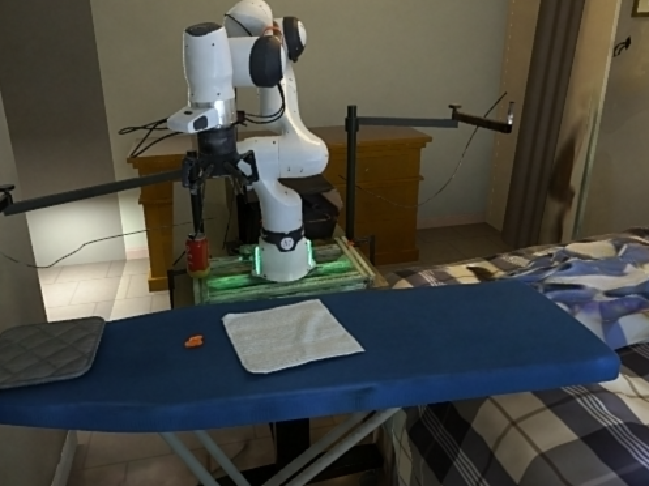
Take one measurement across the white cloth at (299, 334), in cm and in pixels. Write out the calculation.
Real span ≈ 23.3 cm
Opposite edges: (233, 345), (343, 327)
Span in pixels = √((343 - 233)² + (345 - 327)²) = 111 px
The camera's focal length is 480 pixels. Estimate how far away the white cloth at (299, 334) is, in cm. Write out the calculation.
Distance = focal length · real span / span in pixels = 480 · 23.3 / 111 = 100.8 cm
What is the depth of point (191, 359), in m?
0.92
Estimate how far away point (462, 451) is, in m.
1.07
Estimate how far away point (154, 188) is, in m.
2.75
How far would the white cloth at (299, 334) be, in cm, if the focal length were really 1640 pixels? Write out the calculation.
Distance = focal length · real span / span in pixels = 1640 · 23.3 / 111 = 344.3 cm
